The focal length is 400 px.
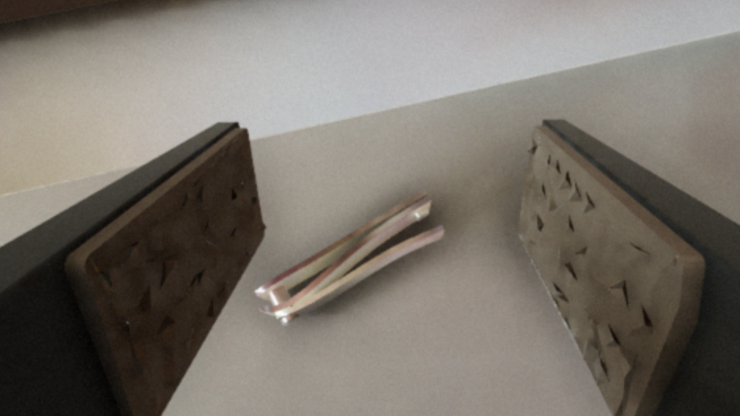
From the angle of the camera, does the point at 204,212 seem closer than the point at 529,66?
Yes

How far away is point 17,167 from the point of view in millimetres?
654

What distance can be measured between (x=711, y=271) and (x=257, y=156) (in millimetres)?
102

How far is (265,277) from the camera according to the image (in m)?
0.101

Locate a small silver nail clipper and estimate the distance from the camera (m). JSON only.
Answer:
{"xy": [390, 227], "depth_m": 0.093}

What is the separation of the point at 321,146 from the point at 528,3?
0.745 meters

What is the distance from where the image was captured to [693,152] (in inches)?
4.07

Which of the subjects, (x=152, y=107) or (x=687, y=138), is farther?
(x=152, y=107)

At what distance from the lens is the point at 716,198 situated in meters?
0.099

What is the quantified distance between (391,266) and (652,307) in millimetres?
64

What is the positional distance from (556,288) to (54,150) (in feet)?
2.628

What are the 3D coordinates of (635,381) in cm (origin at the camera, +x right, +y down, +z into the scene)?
(2.9, 1.9, 4.4)

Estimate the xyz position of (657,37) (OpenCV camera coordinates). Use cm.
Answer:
(49.3, -29.2, 65.0)

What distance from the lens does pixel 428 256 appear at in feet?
0.328

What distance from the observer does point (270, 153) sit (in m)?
0.113

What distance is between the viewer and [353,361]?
0.306ft

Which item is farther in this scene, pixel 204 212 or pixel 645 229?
pixel 204 212

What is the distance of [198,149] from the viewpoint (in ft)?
0.213
